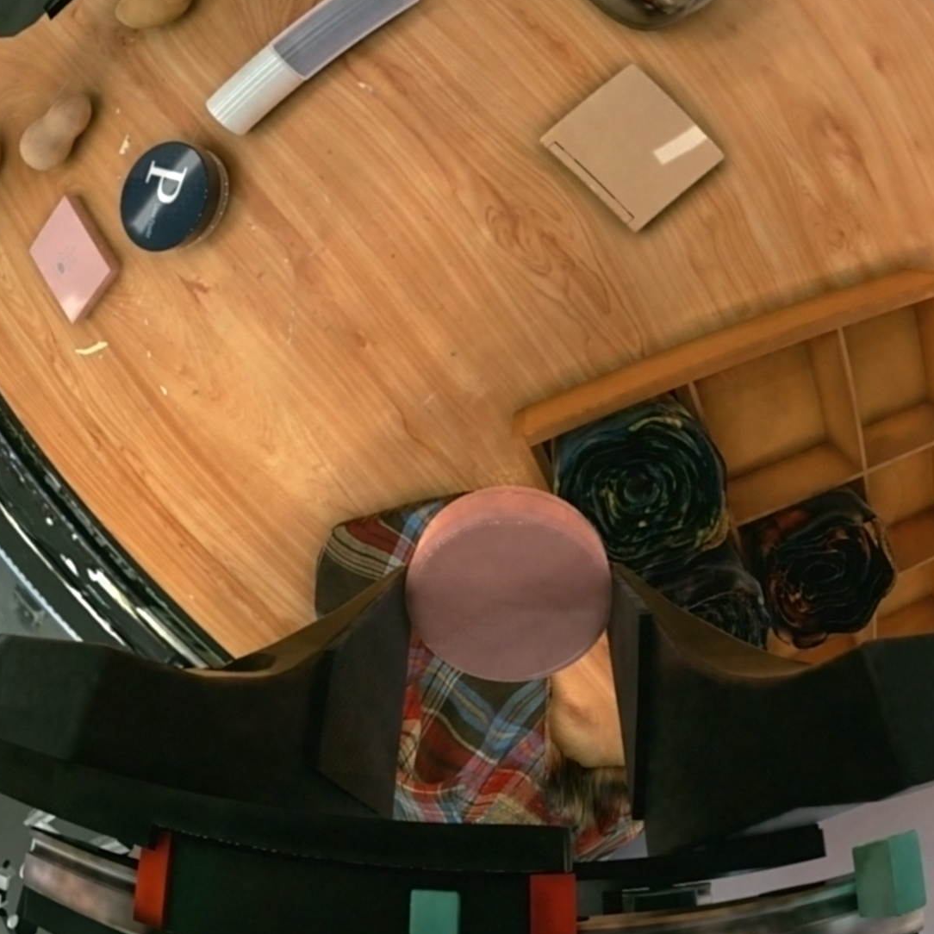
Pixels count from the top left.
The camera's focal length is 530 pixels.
If the hand keeps moving straight where it points, how far until the fingertips are level with the beige square case at (x=628, y=138)?
A: 2.002 meters B: 0.920 meters C: 0.195 meters D: 0.423 meters
C

If the hand keeps moving straight where it points, how far until the fingertips are level with the pink flat case at (x=86, y=274)?
A: 0.190 meters B: 0.029 meters C: 0.102 meters D: 0.055 meters
A

which way to nudge the arm for the beige square case at (x=628, y=138), left or right
A: right B: left
A

to reach the pink flat case at (x=86, y=274) do the jaws go right?
A: Yes B: No
B

